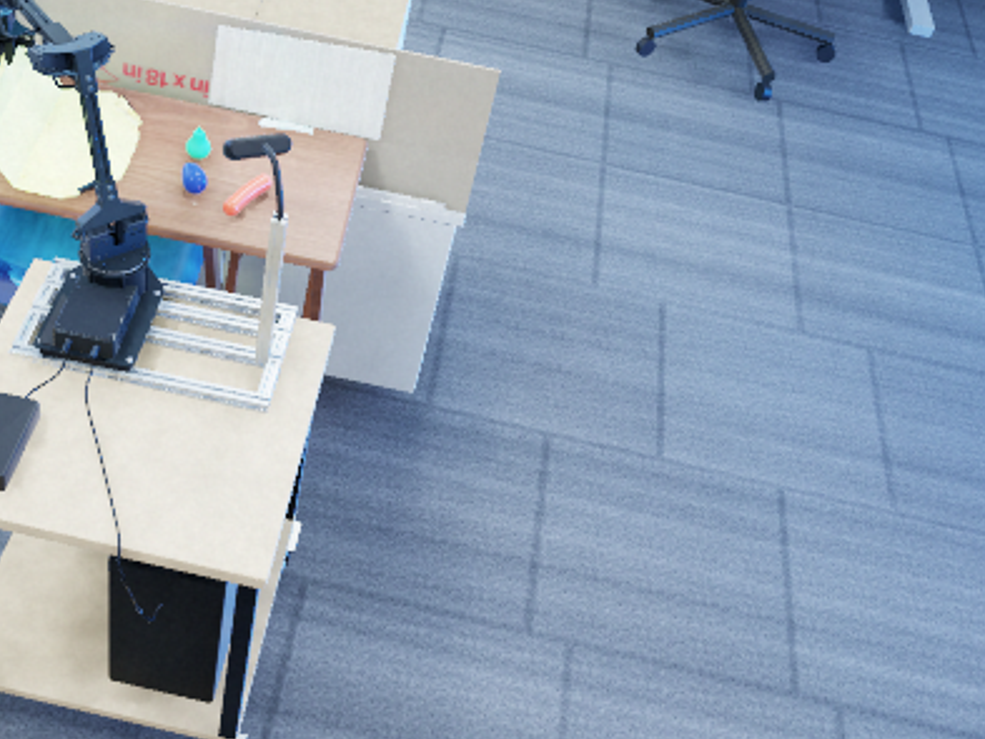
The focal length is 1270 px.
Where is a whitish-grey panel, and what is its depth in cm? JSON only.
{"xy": [284, 86], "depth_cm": 220.5}
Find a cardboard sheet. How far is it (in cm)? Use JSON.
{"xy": [424, 154], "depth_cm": 224.8}
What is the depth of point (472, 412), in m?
2.706
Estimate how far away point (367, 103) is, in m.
2.204
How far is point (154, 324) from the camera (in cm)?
191.1
